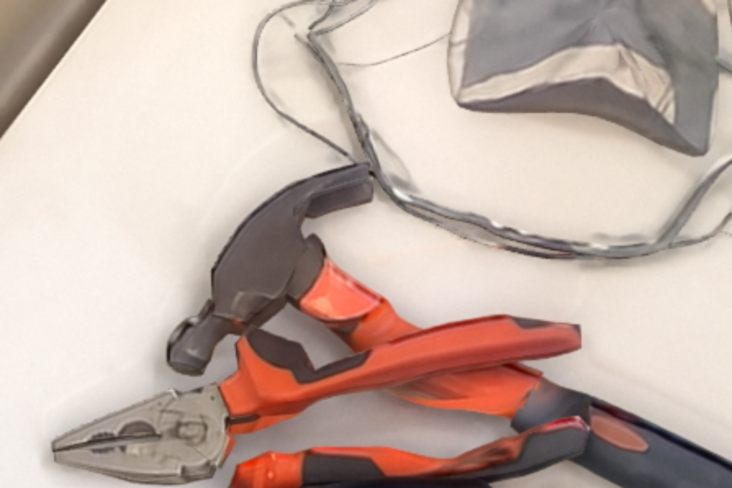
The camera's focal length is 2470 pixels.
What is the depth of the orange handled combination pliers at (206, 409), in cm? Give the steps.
True size ≈ 16.8 cm
Opposite edges: (55, 462), (465, 319)
Apparent size = sqrt((465 - 55)^2 + (462 - 319)^2) = 434 px
Depth = focal length * true size / apparent size = 2470 * 16.8 / 434 = 95.6 cm
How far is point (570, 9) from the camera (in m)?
1.022
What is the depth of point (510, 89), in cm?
101.2
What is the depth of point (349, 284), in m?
0.972
